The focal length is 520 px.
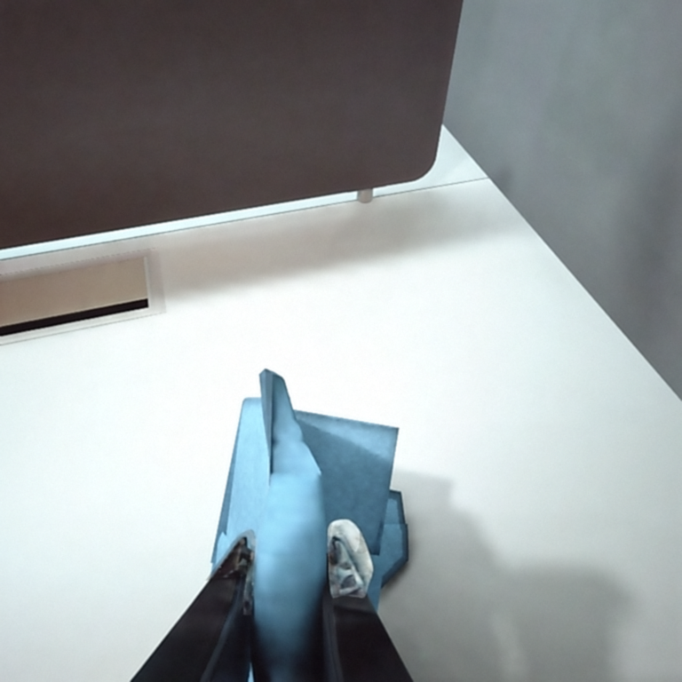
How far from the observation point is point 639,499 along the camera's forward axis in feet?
1.551

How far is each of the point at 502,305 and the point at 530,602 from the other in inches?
13.06

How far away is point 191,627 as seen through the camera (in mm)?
79

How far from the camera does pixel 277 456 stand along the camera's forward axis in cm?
10.8

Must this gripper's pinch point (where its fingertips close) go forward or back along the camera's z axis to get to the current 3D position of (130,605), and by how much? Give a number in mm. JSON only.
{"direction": "forward", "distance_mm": 306}

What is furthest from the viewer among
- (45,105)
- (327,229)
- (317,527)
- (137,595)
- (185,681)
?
(327,229)

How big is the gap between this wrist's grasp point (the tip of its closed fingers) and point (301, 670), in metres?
0.021

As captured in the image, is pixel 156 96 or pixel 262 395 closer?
pixel 262 395

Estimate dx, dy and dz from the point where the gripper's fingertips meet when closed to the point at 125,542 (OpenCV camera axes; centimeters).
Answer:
(-17.2, 12.5, 33.7)

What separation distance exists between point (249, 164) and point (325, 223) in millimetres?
128

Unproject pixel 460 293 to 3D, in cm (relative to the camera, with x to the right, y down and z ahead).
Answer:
(14.6, -5.8, 64.0)

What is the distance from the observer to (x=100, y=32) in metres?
0.508

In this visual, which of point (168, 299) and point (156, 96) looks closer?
point (156, 96)

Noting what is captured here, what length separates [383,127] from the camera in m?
0.676

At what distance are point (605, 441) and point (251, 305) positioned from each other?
0.406 meters

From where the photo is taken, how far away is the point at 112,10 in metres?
0.498

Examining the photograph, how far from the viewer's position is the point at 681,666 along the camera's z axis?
389 millimetres

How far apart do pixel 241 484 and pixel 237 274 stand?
446mm

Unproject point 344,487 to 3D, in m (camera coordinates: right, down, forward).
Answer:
(0.002, 0.078, 0.279)

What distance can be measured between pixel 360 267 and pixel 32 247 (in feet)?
1.402

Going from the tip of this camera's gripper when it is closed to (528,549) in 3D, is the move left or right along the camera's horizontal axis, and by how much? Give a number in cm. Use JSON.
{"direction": "right", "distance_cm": 16.8}

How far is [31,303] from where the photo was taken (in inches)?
24.27

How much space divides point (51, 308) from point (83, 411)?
0.162 metres

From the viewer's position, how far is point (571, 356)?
57.9 centimetres

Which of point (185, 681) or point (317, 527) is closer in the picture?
point (185, 681)

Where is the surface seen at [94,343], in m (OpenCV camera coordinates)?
(-0.273, 0.002, 0.579)

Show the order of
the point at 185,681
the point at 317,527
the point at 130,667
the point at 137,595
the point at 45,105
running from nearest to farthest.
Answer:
the point at 185,681, the point at 317,527, the point at 130,667, the point at 137,595, the point at 45,105
